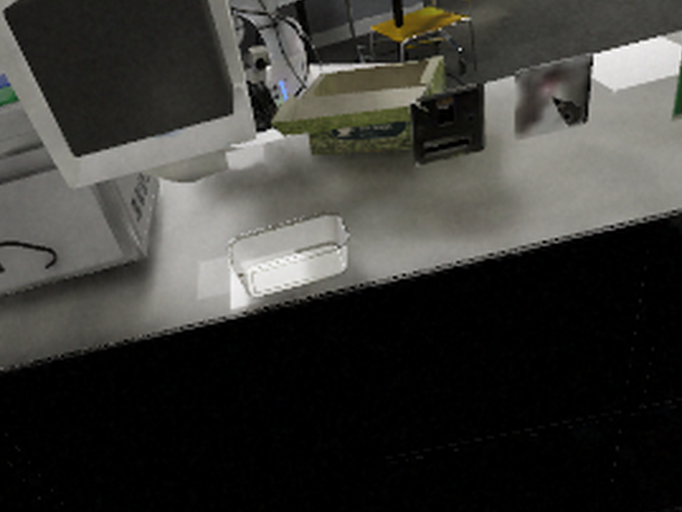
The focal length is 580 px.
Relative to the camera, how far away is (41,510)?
1.018m

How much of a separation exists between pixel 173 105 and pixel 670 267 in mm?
728

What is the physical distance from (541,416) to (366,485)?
337 mm

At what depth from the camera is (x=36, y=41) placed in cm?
58.0

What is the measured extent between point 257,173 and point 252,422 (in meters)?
0.499

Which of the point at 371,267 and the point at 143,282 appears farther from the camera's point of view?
the point at 143,282

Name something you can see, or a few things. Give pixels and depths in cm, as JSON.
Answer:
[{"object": "clear food box", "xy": [315, 244], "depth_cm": 92.6}]

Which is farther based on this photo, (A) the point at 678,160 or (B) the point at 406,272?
(A) the point at 678,160

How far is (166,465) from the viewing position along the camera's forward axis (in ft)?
3.261

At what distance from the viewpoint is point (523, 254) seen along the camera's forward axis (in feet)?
2.765

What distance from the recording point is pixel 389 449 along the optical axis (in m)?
1.057

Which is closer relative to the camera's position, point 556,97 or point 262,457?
point 556,97

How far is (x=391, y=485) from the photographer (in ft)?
3.676

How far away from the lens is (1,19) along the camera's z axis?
1.990 feet

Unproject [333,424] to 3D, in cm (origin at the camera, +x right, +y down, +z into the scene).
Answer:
(-1.8, 28.9, 99.6)

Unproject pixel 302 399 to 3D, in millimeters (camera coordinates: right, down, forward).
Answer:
(-67, 235, 949)

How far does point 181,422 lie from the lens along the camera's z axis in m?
0.937

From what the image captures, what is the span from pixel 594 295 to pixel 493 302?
0.490ft
